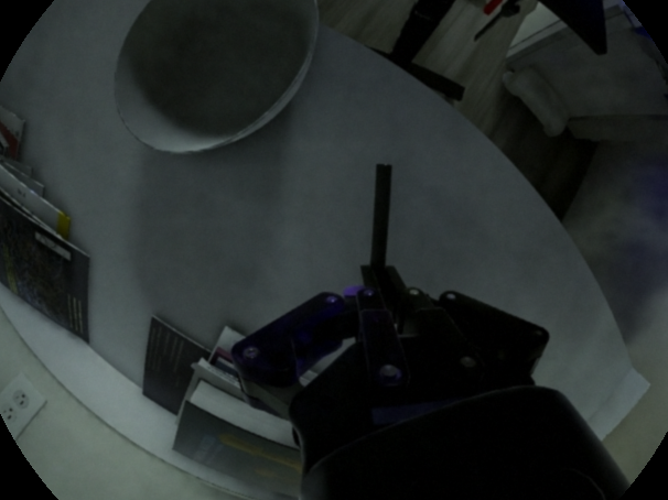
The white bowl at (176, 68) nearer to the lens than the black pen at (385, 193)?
No
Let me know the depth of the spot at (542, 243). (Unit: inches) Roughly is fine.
9
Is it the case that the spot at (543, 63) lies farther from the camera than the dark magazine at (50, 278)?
Yes
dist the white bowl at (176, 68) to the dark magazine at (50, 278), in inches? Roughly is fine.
15
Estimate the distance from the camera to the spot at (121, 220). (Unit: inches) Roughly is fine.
9
